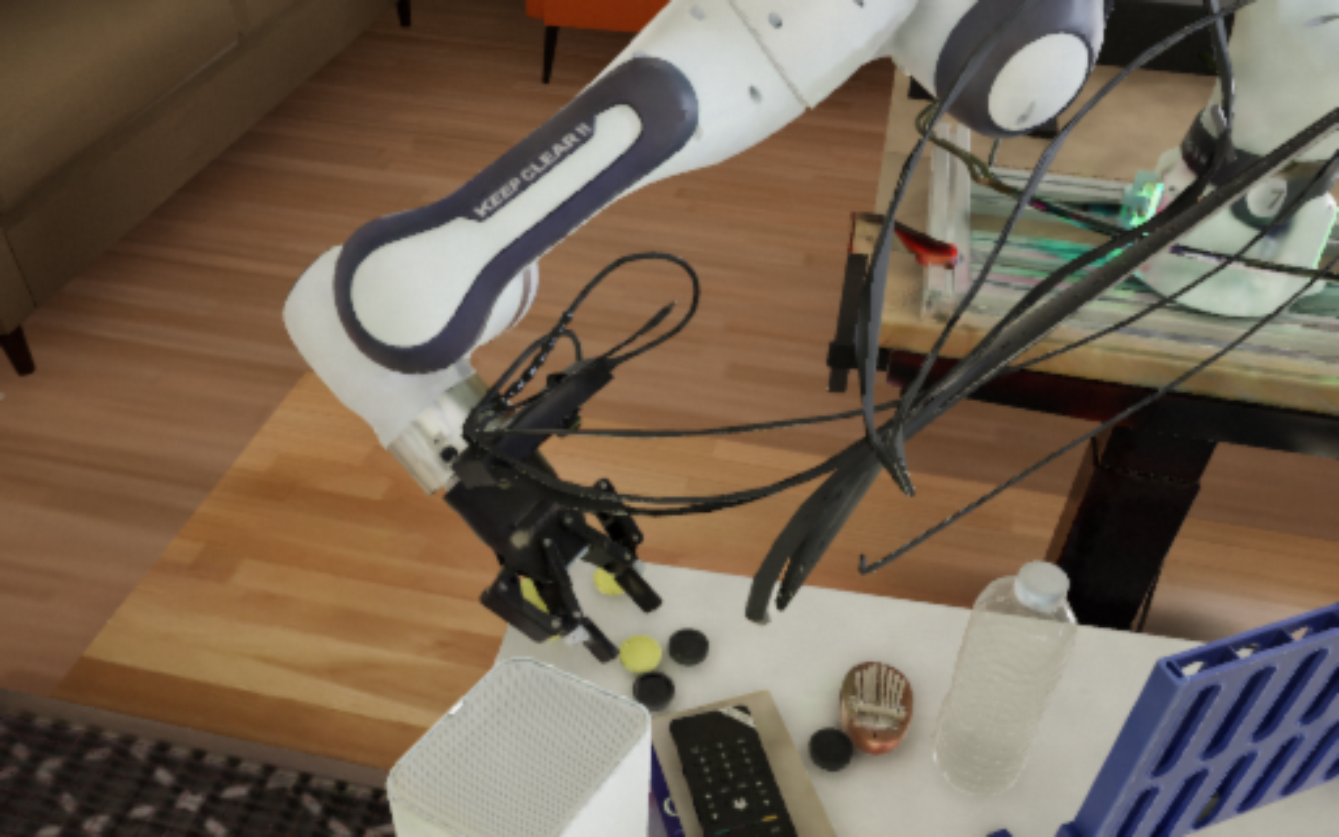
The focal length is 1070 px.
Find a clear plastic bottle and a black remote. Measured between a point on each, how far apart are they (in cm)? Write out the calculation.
Clear plastic bottle: pixel (997, 657), depth ≈ 64.5 cm
Black remote: pixel (725, 804), depth ≈ 67.2 cm
Gap in the image plane ≈ 19.0 cm
Depth gap = 67.2 - 64.5 = 2.7 cm
Straight-line distance = √(gap in the image plane² + depth gap²) = √(19.0² + 2.7²) = 19.2 cm
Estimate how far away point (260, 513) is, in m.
1.782
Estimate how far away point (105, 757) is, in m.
1.431
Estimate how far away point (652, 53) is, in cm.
64.4
